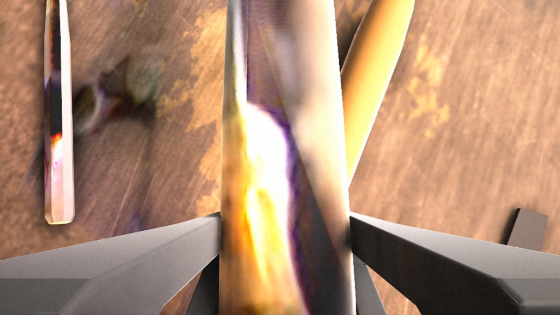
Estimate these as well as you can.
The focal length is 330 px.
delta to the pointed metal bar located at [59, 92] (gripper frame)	left: 12cm, up: 3cm and forward: 8cm
